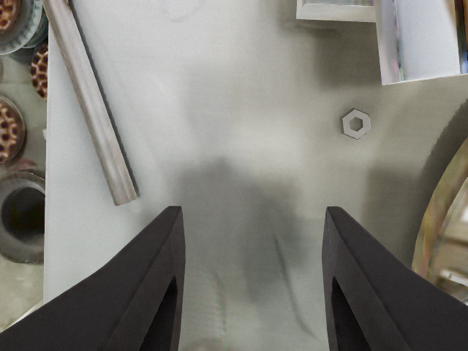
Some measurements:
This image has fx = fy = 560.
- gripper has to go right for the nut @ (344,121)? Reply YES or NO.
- YES
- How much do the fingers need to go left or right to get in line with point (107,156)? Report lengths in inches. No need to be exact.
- 2 in left or so.
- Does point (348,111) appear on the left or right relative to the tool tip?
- For point (348,111), it's right.
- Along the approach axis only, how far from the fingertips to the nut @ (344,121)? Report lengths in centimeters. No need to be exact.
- Approx. 6 cm.
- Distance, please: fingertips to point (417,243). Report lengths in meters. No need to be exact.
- The gap is 0.07 m.
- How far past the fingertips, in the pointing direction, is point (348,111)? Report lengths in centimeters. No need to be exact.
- About 7 cm, forward only.
